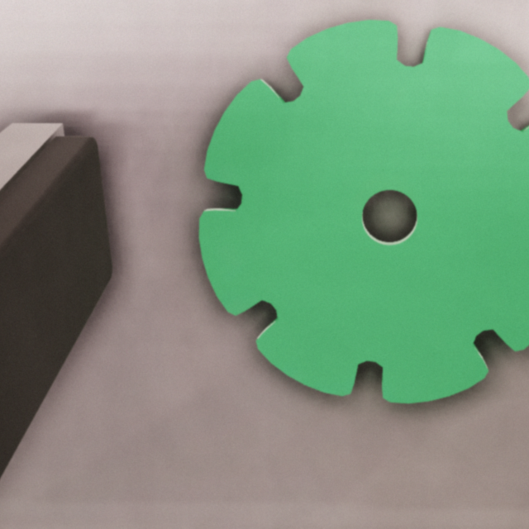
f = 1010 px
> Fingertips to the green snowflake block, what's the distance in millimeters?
11 millimeters.
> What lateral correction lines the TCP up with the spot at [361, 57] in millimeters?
3 millimeters left.
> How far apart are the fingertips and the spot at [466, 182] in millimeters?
9 millimeters.
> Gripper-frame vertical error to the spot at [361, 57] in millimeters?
10 millimeters up.
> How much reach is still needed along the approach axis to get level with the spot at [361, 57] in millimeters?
9 millimeters.
